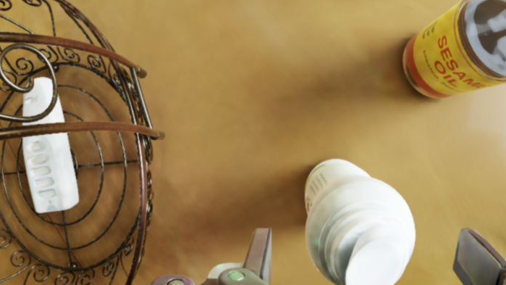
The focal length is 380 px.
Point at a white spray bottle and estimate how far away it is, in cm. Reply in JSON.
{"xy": [381, 241], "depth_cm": 12.5}
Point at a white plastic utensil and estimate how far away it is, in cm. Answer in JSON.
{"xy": [53, 163], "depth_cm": 29.7}
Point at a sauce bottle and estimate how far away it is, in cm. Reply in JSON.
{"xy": [487, 46], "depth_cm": 17.6}
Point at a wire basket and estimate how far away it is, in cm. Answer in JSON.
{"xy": [145, 214], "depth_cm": 21.8}
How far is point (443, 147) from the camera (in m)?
0.321
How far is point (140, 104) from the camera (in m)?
0.207
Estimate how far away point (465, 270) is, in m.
0.145
